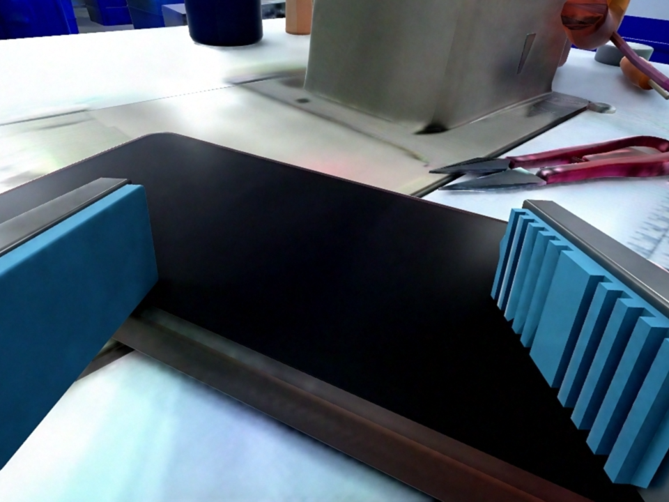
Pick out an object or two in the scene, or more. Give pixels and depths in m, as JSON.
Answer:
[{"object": "red thread snips", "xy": [640, 156], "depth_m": 0.180}]

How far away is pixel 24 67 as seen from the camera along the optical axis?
29.0 cm

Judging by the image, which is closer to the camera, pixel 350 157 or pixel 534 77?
pixel 350 157

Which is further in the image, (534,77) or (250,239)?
(534,77)

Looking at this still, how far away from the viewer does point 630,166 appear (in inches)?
6.87

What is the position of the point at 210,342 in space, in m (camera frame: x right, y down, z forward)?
(-0.023, 0.017, 0.077)

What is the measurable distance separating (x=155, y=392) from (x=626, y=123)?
0.286m

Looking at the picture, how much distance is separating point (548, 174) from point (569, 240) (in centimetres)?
11.8

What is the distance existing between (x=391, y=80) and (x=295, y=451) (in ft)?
0.637

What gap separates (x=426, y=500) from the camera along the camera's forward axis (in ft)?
0.234

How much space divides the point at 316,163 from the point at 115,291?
0.120 meters

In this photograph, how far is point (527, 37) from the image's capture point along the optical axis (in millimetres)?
232

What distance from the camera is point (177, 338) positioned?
0.079 m

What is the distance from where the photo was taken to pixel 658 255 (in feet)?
0.437

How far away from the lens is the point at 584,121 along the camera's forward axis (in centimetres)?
24.2

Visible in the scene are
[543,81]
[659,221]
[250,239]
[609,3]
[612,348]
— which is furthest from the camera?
[543,81]

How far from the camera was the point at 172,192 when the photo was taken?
121 mm

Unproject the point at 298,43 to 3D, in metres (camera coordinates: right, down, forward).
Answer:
(-0.035, -0.203, 0.401)
